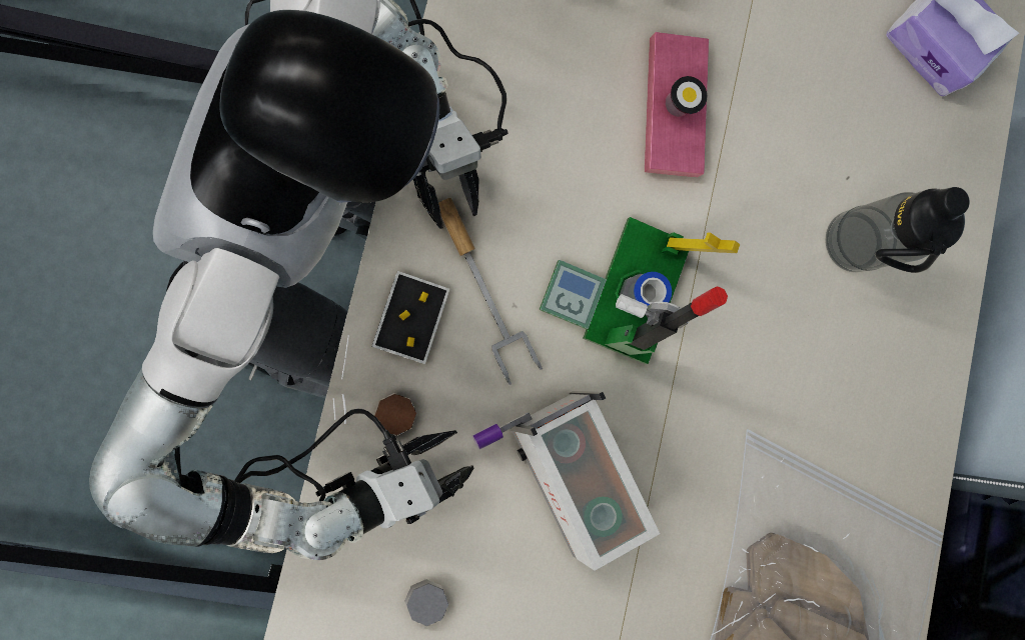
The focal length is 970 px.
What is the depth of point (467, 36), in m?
1.16
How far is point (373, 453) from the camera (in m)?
1.11
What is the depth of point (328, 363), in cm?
130.9
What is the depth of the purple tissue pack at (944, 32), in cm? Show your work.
True size ≈ 12.5 cm
Endpoints: (912, 3), (985, 69)
Apparent size = sqrt((985 - 912)^2 + (69 - 3)^2) = 98 px
Distance = focal length * true size / apparent size = 970 * 12.5 / 98 = 123.7 cm
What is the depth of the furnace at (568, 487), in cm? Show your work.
True size ≈ 18.2 cm
Endpoints: (536, 412), (602, 566)
Apparent size = sqrt((602 - 536)^2 + (566 - 412)^2) = 168 px
Distance = focal length * true size / apparent size = 970 * 18.2 / 168 = 105.1 cm
